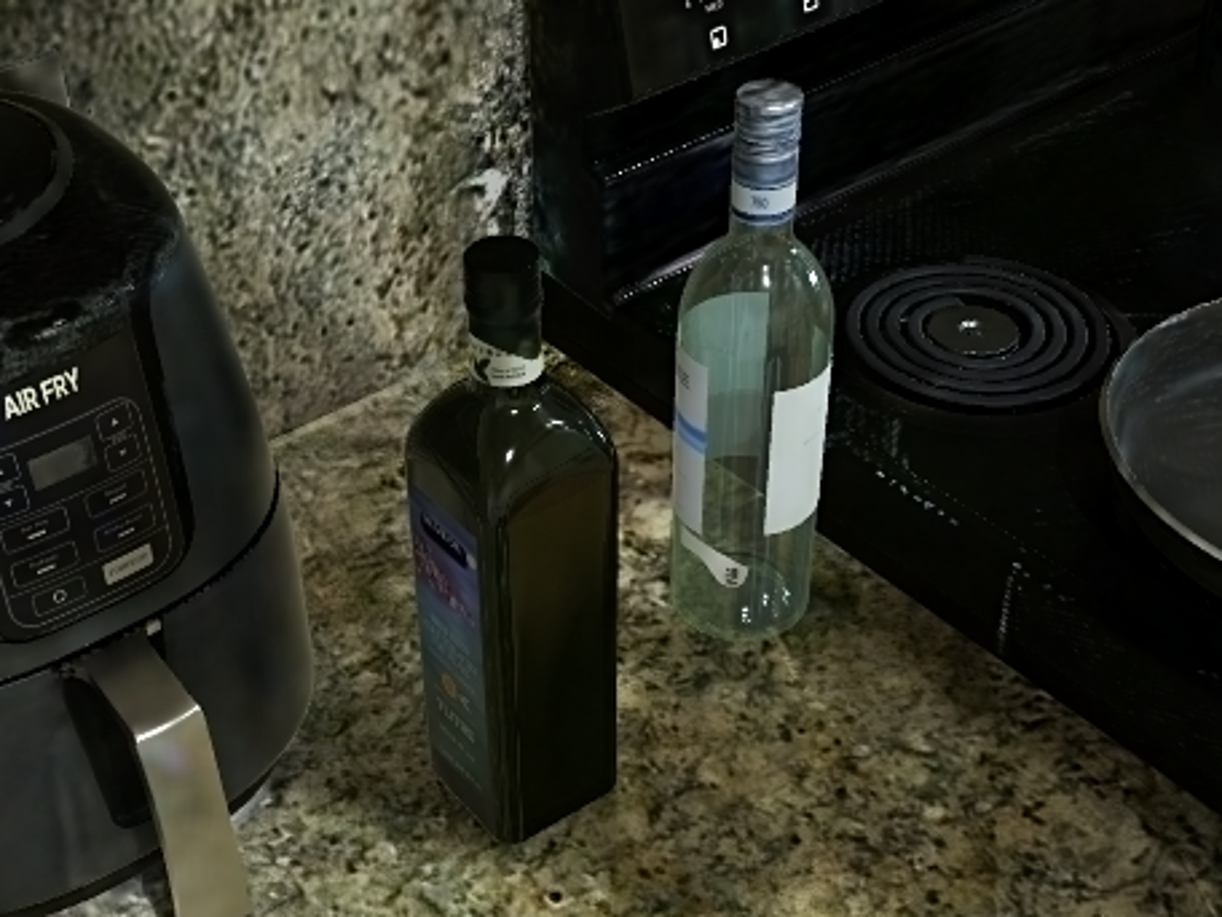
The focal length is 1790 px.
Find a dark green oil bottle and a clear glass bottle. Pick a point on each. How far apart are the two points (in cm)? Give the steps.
Dark green oil bottle: at (502, 706), depth ≈ 80.7 cm
Clear glass bottle: at (770, 451), depth ≈ 88.2 cm
Offset in the image plane ≈ 17.9 cm
Depth offset = 88.2 − 80.7 = 7.5 cm
Distance = √(offset in the image plane² + depth offset²) = √(17.9² + 7.5²) = 19.4 cm
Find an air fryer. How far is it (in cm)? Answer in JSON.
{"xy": [12, 773], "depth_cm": 76.7}
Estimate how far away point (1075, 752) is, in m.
0.89
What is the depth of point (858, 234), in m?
1.18
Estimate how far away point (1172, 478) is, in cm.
94.4
